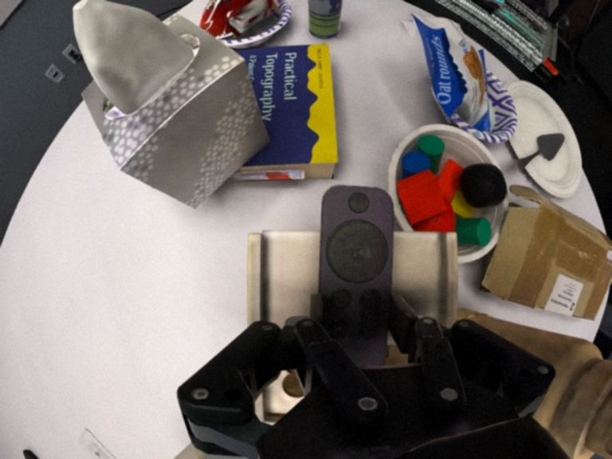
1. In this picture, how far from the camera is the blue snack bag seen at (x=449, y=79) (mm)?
I'd say 248 mm.
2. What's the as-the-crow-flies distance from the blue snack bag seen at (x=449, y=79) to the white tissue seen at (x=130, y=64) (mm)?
Just about 318 mm.
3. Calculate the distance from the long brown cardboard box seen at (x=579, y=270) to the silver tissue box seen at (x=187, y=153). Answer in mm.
The distance is about 480 mm.
